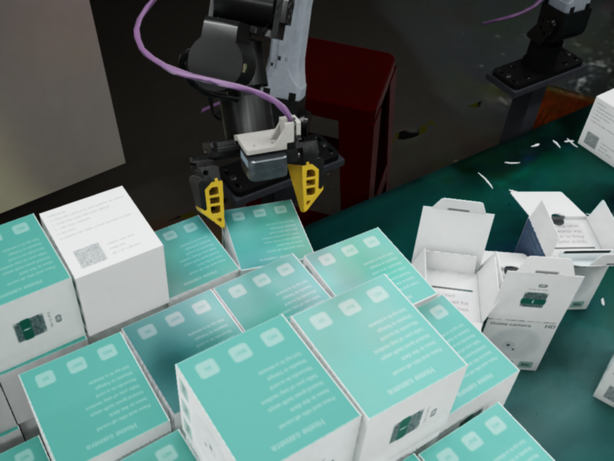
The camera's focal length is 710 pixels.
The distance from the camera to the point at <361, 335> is 51.8 cm.
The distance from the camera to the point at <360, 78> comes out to 179.5 cm.
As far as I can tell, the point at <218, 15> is 78.5 cm from the camera.
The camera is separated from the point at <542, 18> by 134.4 cm.
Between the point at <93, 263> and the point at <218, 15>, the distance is 30.9 cm.
